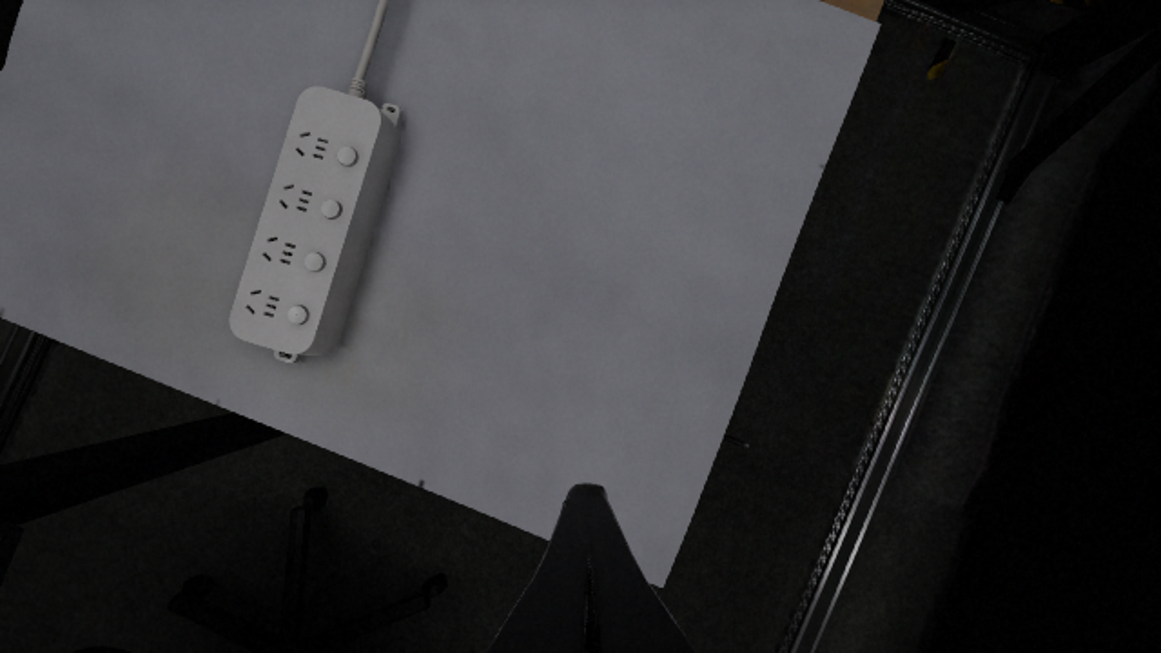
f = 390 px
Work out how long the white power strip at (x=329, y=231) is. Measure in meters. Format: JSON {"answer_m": 0.225}
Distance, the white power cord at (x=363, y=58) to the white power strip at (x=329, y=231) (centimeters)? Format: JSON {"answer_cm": 14.0}
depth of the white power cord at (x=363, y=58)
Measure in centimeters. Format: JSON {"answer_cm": 30.5}
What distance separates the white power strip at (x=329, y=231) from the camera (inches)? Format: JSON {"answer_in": 11.6}
